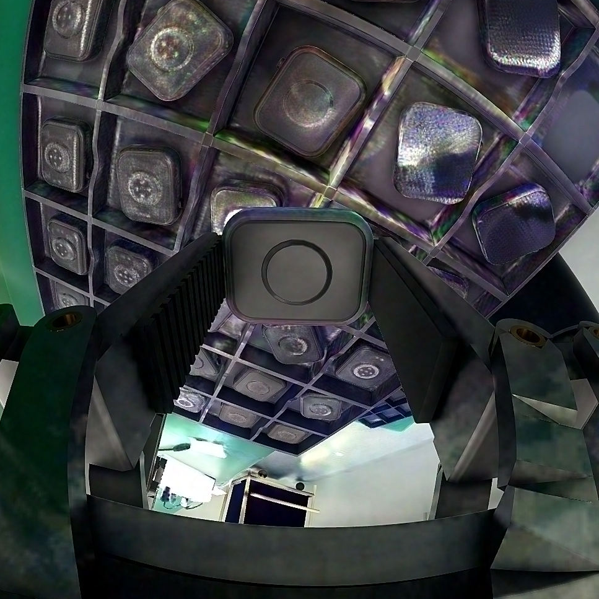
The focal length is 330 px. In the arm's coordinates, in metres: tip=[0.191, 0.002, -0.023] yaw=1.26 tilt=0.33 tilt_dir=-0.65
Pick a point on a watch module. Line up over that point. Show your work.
Watch module: at (307, 111)
Where the gripper would land: (314, 183)
Gap right in the image ≈ -0.003 m
Gap up in the image ≈ 0.040 m
Image right, in the arm's axes = (cos(yaw), sin(yaw)) = (cos(1.26), sin(1.26)) = (0.306, 0.952)
Image up, in the arm's axes = (-sin(yaw), cos(yaw)) = (-0.952, 0.306)
Move = gap right × image right + gap up × image up = -0.003 × (0.306, 0.952) + 0.040 × (-0.952, 0.306) = (-0.039, 0.009) m
Goal = tip + move = (0.191, 0.002) + (-0.039, 0.009) = (0.152, 0.011) m
Distance to move = √((-0.039)² + 0.009²) = 0.040 m
Lined up before the move (within 0.02 m)? 0.040 ≥ 0.02, so no
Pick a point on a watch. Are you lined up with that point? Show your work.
Watch: at (75, 147)
Where the gripper would land: (314, 183)
Gap right in the image ≈ -0.136 m
Gap up in the image ≈ 0.030 m
Image right, in the arm's axes = (cos(yaw), sin(yaw)) = (cos(1.26), sin(1.26)) = (0.306, 0.952)
Image up, in the arm's axes = (-sin(yaw), cos(yaw)) = (-0.952, 0.306)
Move = gap right × image right + gap up × image up = -0.136 × (0.306, 0.952) + 0.030 × (-0.952, 0.306) = (-0.070, -0.120) m
Goal = tip + move = (0.191, 0.002) + (-0.070, -0.120) = (0.121, -0.118) m
Distance to move = √((-0.070)² + (-0.120)²) = 0.139 m
Lined up (within 0.02 m)? 0.139 ≥ 0.02, so no
